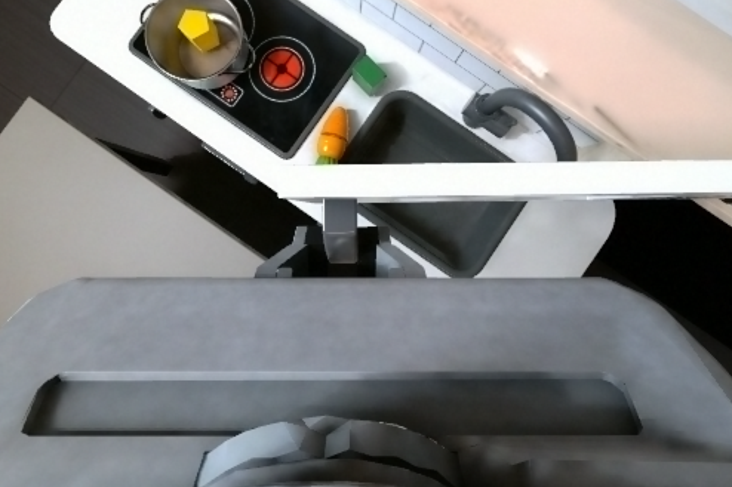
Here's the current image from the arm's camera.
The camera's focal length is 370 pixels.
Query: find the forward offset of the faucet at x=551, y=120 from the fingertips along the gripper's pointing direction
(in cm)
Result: 21.5
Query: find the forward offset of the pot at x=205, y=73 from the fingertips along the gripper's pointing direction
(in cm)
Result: 38.0
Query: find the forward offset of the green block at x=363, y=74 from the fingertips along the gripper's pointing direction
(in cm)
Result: 34.6
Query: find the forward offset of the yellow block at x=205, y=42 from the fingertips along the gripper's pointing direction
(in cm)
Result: 37.8
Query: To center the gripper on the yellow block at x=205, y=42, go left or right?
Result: left
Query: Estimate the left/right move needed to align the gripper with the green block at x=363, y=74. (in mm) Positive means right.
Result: 19
